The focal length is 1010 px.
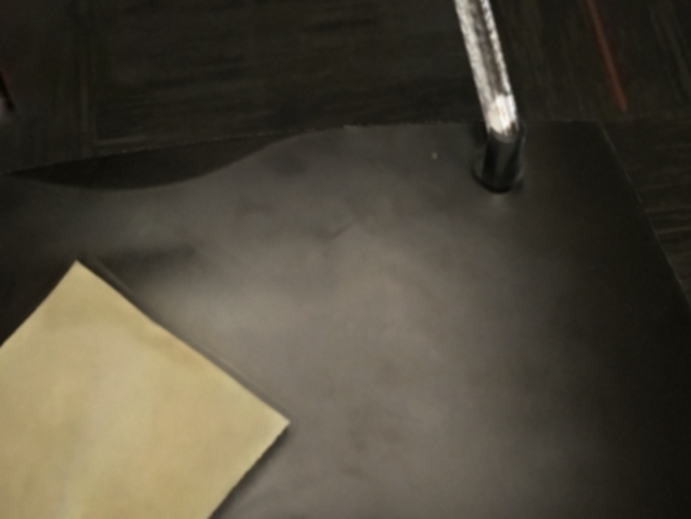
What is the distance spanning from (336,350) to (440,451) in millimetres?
55

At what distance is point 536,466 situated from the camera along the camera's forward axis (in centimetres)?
35.3

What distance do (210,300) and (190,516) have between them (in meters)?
0.085

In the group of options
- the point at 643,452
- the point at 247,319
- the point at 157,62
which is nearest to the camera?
the point at 643,452

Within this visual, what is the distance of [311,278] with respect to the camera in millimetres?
394

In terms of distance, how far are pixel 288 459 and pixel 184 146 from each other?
14.4 centimetres

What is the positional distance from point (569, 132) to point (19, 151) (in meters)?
1.373

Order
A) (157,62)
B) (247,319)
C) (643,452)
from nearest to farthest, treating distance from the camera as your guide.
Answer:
(643,452) → (247,319) → (157,62)

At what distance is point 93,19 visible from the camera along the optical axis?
5.799ft

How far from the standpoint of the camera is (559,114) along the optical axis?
1.634 m

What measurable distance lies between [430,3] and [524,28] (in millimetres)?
168

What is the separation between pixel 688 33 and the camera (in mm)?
1702

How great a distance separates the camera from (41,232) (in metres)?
0.412

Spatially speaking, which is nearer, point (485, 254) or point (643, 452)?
point (643, 452)

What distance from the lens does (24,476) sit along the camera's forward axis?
1.185ft

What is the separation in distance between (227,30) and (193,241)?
55.12 inches

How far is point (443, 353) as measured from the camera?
376mm

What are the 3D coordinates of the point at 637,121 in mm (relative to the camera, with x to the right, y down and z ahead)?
(474, -223, 1620)

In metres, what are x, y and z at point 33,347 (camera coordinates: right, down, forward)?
(-0.117, 0.033, 0.384)

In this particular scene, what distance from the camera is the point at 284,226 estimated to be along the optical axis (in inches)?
16.00

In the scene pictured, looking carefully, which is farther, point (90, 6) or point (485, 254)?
point (90, 6)

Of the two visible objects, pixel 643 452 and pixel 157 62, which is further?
pixel 157 62

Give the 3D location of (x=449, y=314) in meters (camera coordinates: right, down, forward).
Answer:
(0.040, 0.021, 0.384)
